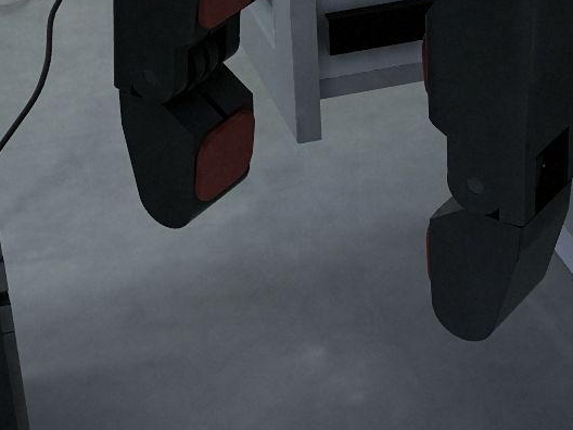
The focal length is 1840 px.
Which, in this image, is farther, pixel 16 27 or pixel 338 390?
pixel 16 27

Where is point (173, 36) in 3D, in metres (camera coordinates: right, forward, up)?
(-0.040, 0.647, 0.063)

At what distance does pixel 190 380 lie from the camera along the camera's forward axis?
1449mm

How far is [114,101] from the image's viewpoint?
183.8 cm

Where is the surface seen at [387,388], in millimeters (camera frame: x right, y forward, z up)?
(79, 1430, -135)

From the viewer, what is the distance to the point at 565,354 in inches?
57.30

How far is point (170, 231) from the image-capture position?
163.2 cm

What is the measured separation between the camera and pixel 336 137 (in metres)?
1.759

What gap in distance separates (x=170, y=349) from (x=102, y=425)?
0.105 m

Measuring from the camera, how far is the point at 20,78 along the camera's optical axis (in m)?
1.887

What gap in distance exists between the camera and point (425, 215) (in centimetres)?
163.6

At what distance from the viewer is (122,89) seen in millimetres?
675

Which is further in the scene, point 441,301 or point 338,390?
point 338,390

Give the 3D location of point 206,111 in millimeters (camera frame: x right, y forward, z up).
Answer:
(-29, 677, 38)

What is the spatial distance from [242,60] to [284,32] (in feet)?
2.491

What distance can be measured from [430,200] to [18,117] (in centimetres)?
38.2

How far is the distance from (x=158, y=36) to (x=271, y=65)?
0.551 meters

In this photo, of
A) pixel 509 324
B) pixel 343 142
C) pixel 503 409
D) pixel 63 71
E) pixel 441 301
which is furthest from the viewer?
pixel 63 71

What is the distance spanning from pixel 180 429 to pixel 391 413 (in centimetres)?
16.1

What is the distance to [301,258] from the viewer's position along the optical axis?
5.205 feet

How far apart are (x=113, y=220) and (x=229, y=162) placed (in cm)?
96.9

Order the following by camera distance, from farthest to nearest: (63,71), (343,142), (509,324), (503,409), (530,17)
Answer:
1. (63,71)
2. (343,142)
3. (509,324)
4. (503,409)
5. (530,17)
